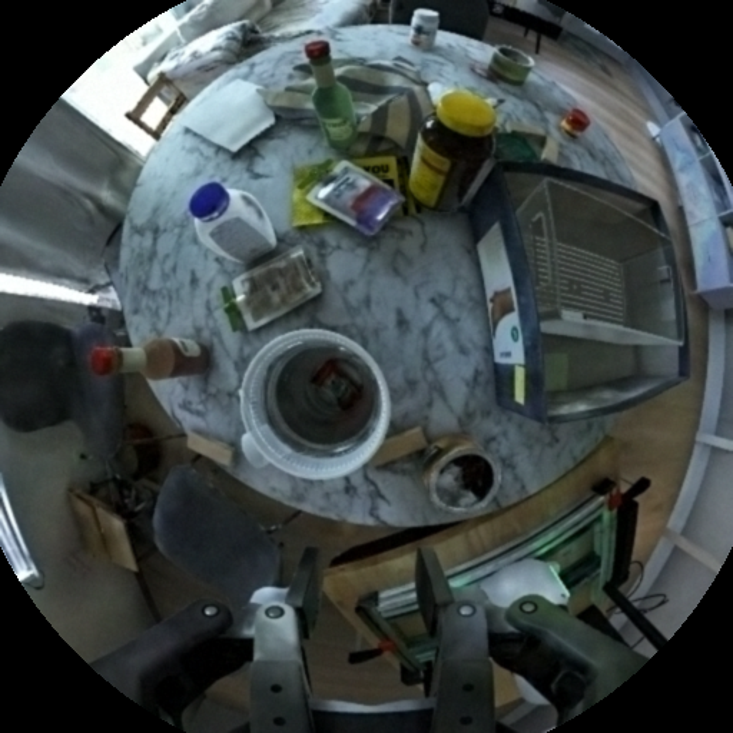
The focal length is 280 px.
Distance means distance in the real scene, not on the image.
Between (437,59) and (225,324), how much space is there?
655 millimetres

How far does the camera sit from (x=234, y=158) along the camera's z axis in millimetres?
330

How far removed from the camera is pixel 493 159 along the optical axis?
0.319 meters

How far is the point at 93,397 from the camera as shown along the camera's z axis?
670 mm

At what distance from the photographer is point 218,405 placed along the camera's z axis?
34.6 centimetres

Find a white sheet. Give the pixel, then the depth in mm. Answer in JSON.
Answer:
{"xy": [218, 123], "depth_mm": 313}

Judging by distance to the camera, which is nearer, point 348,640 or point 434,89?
point 434,89

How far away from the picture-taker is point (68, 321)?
756 mm

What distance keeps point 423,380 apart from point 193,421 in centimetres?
32.4

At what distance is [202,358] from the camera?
12.57 inches

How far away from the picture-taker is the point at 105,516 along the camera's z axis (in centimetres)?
84.4

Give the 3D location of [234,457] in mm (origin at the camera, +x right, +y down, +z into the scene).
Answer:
(-180, 124, 340)

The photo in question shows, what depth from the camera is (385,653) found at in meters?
0.394

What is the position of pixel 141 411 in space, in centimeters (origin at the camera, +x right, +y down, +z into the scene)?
(-117.8, 23.6, 112.7)

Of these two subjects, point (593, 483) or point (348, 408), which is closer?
point (348, 408)

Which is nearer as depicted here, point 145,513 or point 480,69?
point 480,69

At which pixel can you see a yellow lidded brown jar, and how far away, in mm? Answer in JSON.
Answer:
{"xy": [433, 176], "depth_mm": 249}

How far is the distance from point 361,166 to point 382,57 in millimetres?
336

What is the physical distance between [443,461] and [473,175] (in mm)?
308
